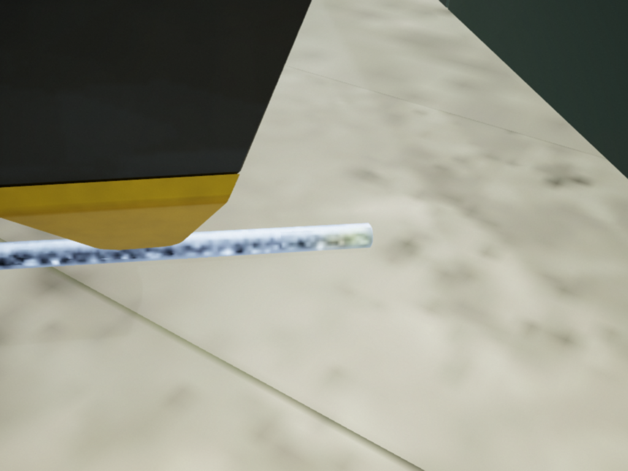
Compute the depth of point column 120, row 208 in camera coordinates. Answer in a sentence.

The distance from the camera to point column 120, row 208 is 9.2cm.

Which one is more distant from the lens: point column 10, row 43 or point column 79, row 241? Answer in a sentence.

Between point column 10, row 43 and point column 79, row 241, the object deeper in the scene is point column 79, row 241.

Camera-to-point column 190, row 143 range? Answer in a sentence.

Point column 190, row 143 appears at a camera distance of 8.8cm.

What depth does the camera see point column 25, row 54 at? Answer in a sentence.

From the viewpoint of this photo, point column 25, row 54 is 7.7cm away.

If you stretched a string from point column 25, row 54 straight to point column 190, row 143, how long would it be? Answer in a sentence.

The 3D distance between point column 25, row 54 and point column 190, row 143 comes to 2.3cm.

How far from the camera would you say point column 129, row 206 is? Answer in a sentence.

Point column 129, row 206 sits 9.2cm from the camera.

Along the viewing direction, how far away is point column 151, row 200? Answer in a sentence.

The scene depth at point column 151, row 200 is 9.2cm.

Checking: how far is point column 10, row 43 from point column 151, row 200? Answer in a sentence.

The distance separating point column 10, row 43 and point column 151, row 200 is roughly 2.7cm.

